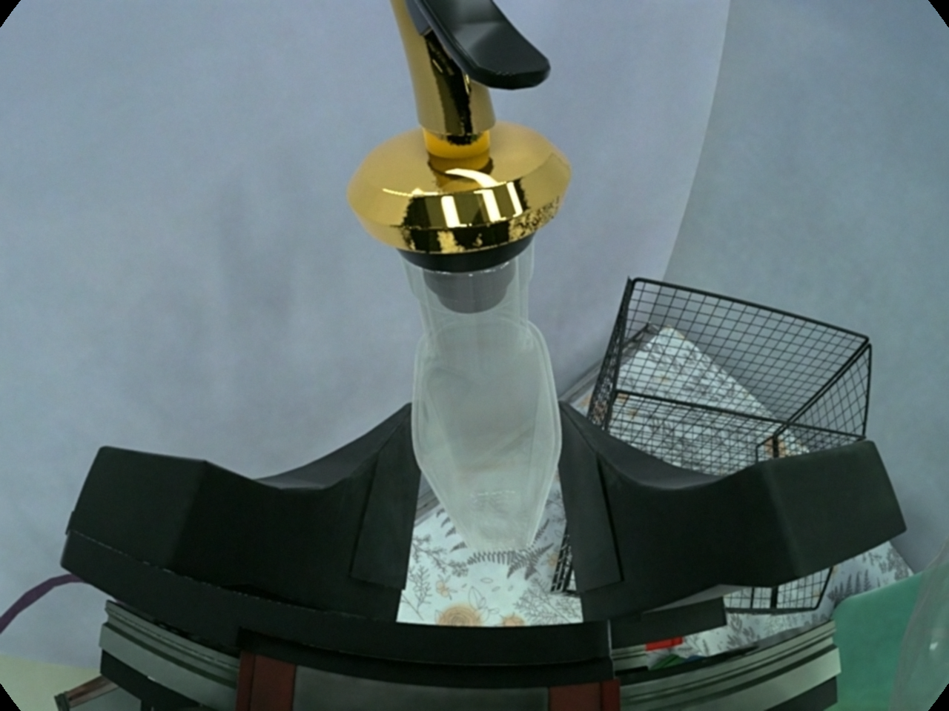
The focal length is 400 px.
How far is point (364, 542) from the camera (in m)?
0.081
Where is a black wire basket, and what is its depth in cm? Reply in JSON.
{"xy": [629, 286], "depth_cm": 28.7}
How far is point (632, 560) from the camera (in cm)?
6.6
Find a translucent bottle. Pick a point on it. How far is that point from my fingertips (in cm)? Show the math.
Where the fingertips would meet: pixel (487, 395), depth: about 14.0 cm
Translucent bottle: pixel (481, 336), depth: about 8.3 cm
Ahead = object depth - fingertip depth = 8.3 - 14.0 = -5.7 cm
Right of the fingertips: about -0.3 cm
Down from the fingertips: about -1.8 cm
Straight-line distance = sqrt(ahead^2 + right^2 + down^2) = sqrt((-5.7)^2 + (-0.3)^2 + (-1.8)^2) = 6.0 cm
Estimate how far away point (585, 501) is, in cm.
9.8
